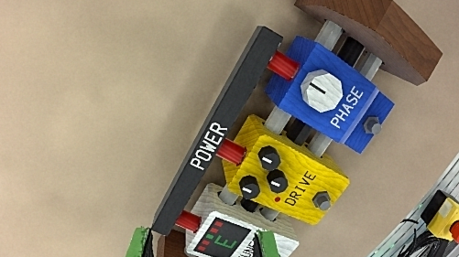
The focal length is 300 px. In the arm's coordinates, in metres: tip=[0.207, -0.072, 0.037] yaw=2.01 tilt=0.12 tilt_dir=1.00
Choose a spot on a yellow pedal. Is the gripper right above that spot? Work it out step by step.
Yellow pedal: at (262, 177)
Where the gripper would land: (198, 167)
Offset right in the picture ~ 0.049 m
Offset up in the picture ~ -0.010 m
Picture right, in the arm's axes = (cos(yaw), sin(yaw)) = (cos(2.01), sin(2.01)) = (-0.425, 0.905)
Picture up, in the arm's axes = (-sin(yaw), cos(yaw)) = (-0.905, -0.425)
Move = offset right * picture right + offset up * picture up = 0.049 * (-0.425, 0.905) + (-0.010) * (-0.905, -0.425) = (-0.012, 0.049) m
New position = tip + move = (0.207, -0.072) + (-0.012, 0.049) = (0.195, -0.023) m
Length of the move = sqrt((-0.012)**2 + 0.049**2) = 0.050 m
Lined up (within 0.02 m)? 0.050 >= 0.02, so no
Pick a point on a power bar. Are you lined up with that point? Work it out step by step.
Power bar: at (213, 142)
Where the gripper would land: (198, 167)
Offset right in the picture ~ 0.011 m
Offset up in the picture ~ 0.020 m
Picture right, in the arm's axes = (cos(yaw), sin(yaw)) = (cos(2.01), sin(2.01)) = (-0.425, 0.905)
Picture up, in the arm's axes = (-sin(yaw), cos(yaw)) = (-0.905, -0.425)
Move = offset right * picture right + offset up * picture up = 0.011 * (-0.425, 0.905) + 0.020 * (-0.905, -0.425) = (-0.023, 0.001) m
New position = tip + move = (0.207, -0.072) + (-0.023, 0.001) = (0.184, -0.071) m
Length of the move = sqrt((-0.023)**2 + 0.001**2) = 0.023 m
Lined up (within 0.02 m)? 0.023 >= 0.02, so no
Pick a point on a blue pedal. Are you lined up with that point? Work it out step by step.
Blue pedal: at (319, 99)
Where the gripper would land: (198, 167)
Offset right in the picture ~ 0.080 m
Offset up in the picture ~ 0.058 m
Picture right, in the arm's axes = (cos(yaw), sin(yaw)) = (cos(2.01), sin(2.01)) = (-0.425, 0.905)
Picture up, in the arm's axes = (-sin(yaw), cos(yaw)) = (-0.905, -0.425)
Move = offset right * picture right + offset up * picture up = 0.080 * (-0.425, 0.905) + 0.058 * (-0.905, -0.425) = (-0.086, 0.048) m
New position = tip + move = (0.207, -0.072) + (-0.086, 0.048) = (0.121, -0.024) m
Length of the move = sqrt((-0.086)**2 + 0.048**2) = 0.098 m
Lined up (within 0.02 m)? 0.098 >= 0.02, so no
